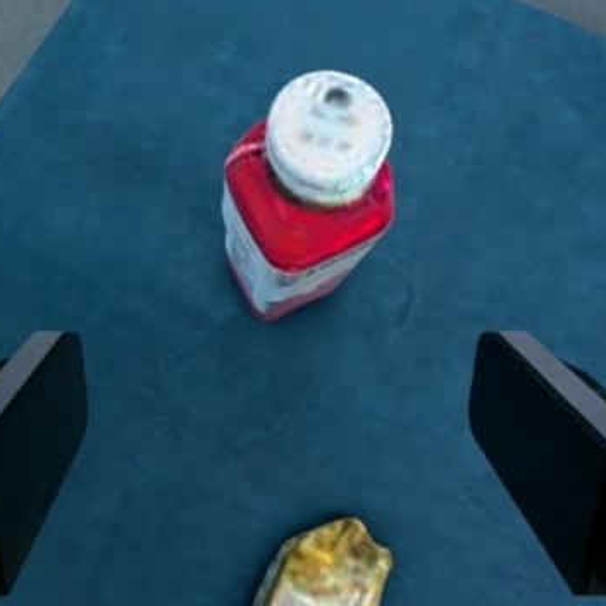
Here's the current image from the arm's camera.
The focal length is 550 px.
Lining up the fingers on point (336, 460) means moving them 2 in to the right and 6 in down.
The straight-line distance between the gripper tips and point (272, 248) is 4 in.
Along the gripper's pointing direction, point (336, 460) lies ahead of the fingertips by 7 in.
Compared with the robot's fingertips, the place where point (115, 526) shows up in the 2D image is lower.
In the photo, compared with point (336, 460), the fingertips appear higher.
